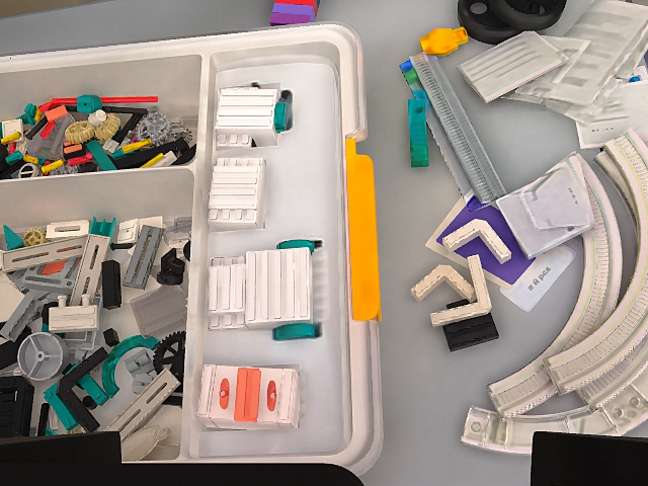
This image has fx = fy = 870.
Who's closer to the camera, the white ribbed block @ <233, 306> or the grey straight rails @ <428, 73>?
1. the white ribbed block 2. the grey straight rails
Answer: 1.
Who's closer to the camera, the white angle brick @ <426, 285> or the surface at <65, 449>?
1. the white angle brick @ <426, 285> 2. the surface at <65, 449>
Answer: 2.
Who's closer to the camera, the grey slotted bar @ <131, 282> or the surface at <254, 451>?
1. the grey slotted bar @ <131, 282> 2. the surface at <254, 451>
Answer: 2.
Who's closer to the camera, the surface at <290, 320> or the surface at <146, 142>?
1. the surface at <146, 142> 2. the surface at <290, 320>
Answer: 2.
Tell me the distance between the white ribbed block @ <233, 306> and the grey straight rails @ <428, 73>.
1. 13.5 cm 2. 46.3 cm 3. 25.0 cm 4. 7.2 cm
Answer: 3.
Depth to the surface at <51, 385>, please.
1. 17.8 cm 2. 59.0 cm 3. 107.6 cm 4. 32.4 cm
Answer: 2.
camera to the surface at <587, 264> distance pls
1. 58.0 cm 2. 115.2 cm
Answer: 1.
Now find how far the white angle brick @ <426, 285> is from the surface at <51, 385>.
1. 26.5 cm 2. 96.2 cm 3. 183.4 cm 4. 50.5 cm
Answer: 1.
